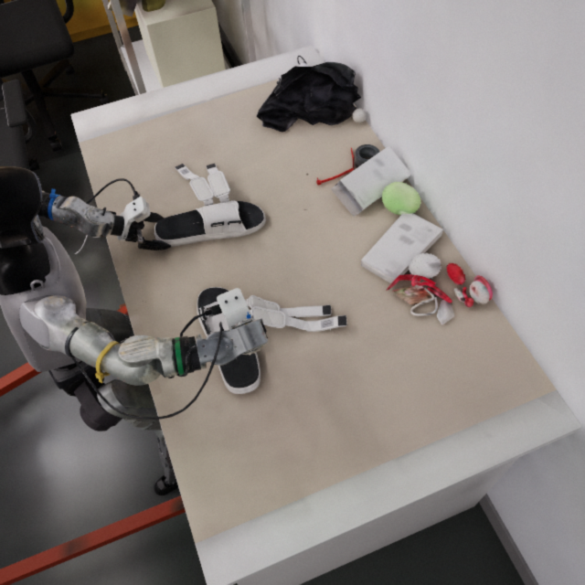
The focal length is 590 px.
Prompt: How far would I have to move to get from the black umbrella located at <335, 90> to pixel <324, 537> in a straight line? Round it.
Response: about 4 ft

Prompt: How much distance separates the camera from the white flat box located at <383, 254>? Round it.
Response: about 5 ft

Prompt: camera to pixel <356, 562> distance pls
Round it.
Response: about 6 ft

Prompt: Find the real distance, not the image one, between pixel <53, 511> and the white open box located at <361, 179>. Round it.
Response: about 5 ft

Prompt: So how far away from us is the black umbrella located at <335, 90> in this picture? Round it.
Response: about 5 ft

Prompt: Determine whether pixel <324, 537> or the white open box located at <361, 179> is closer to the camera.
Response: pixel <324, 537>

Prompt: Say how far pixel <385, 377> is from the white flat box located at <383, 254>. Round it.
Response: about 1 ft

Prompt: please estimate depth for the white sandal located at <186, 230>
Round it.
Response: about 5 ft

